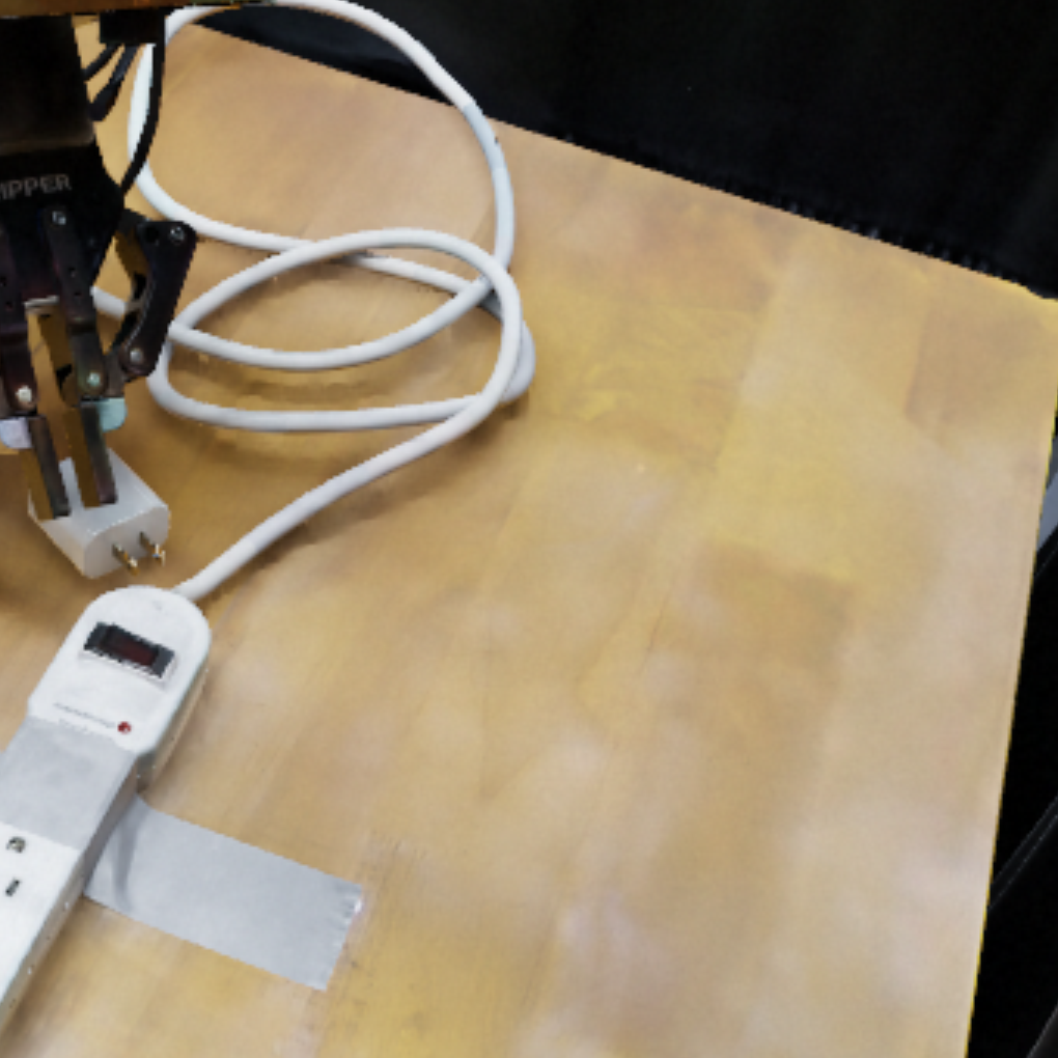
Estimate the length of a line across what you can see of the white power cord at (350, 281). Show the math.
True size ≈ 16.0 cm
Edge pixels: (196, 300), (510, 262)
Size in pixels = √((510 − 196)² + (300 − 262)²) = 316 px
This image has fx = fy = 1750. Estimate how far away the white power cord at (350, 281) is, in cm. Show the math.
Depth = focal length × true size / size in pixels = 1750 × 16.0 / 316 = 88.6 cm
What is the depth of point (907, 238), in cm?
97.1
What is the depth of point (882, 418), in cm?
84.2
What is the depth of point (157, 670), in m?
0.64
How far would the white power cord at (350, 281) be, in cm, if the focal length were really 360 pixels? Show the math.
Depth = focal length × true size / size in pixels = 360 × 16.0 / 316 = 18.2 cm
